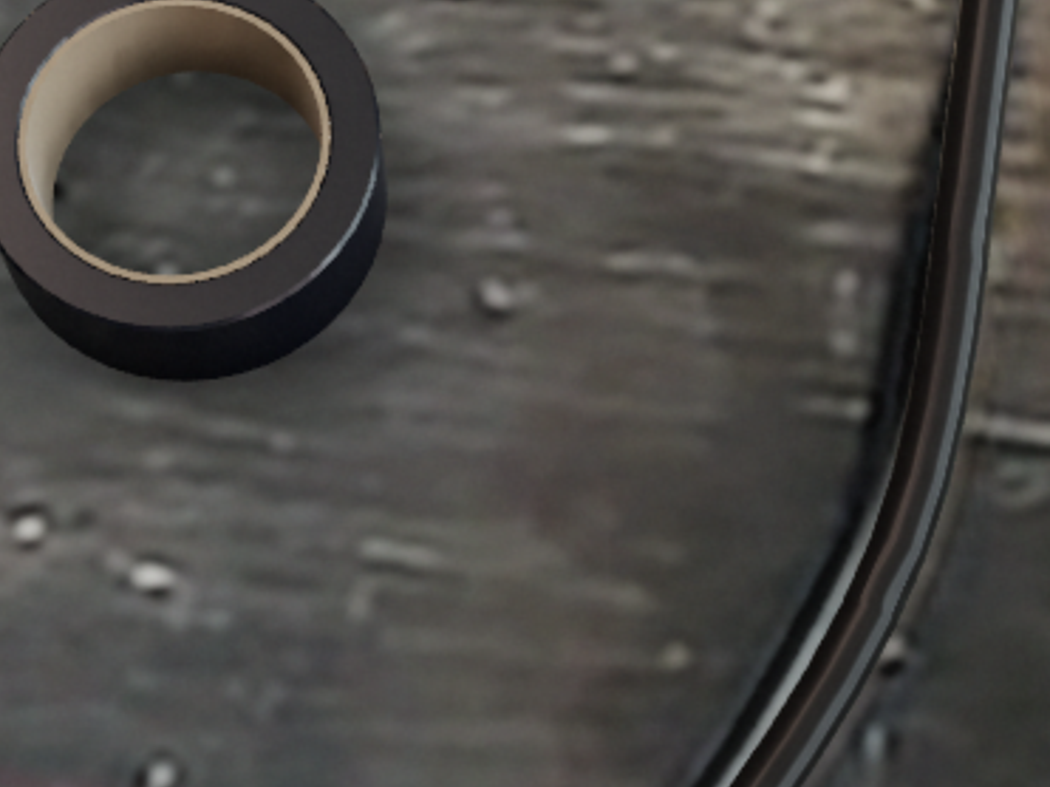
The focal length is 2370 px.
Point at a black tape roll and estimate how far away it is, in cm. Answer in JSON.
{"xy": [117, 38], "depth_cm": 28.3}
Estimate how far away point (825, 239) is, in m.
0.29
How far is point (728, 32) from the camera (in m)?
0.30
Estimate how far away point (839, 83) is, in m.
0.29
